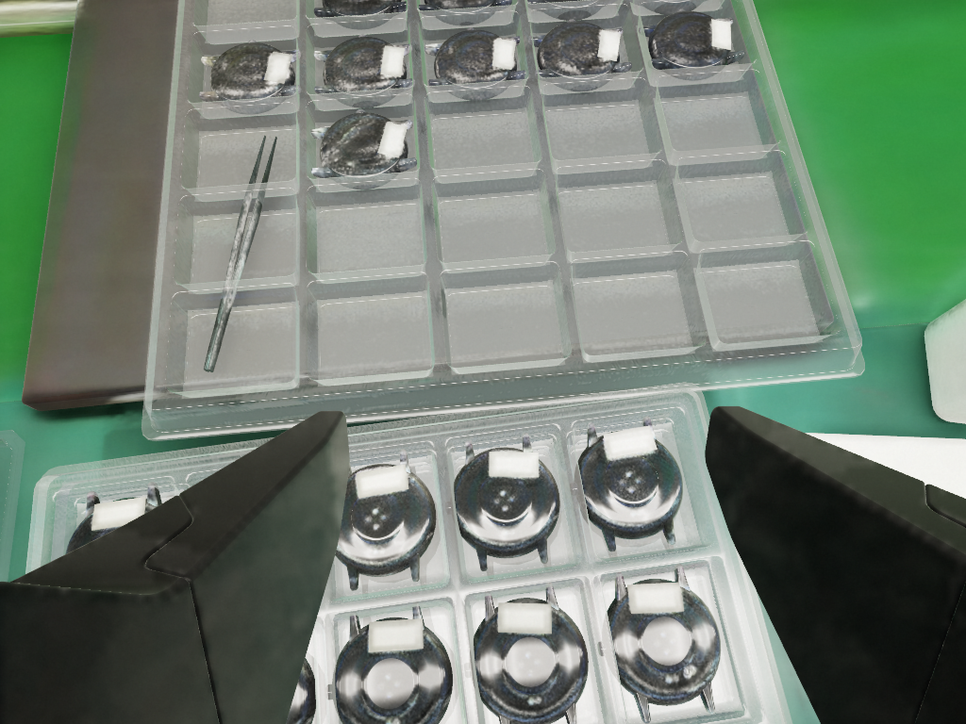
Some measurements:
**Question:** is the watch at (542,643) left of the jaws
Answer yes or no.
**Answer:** no

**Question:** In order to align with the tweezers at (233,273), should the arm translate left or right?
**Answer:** left

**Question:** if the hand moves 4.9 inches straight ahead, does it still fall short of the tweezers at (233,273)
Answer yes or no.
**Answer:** yes

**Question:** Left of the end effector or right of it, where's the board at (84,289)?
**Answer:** left

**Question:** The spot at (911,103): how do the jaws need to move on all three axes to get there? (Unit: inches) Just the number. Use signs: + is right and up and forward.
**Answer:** (10.2, 1.5, 12.9)

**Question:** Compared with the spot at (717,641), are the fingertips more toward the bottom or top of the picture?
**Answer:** top

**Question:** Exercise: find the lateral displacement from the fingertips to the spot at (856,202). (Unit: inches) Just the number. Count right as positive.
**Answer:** 8.3

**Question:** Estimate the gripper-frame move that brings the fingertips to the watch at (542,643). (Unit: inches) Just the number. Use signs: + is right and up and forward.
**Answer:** (0.7, -5.7, 3.8)

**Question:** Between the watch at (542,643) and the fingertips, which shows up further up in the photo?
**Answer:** the fingertips

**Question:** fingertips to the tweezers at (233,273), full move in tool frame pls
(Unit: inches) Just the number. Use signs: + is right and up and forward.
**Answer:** (-4.8, -1.3, 8.7)

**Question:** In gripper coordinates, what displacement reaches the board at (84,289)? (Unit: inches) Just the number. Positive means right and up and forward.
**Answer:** (-7.7, -1.7, 8.9)

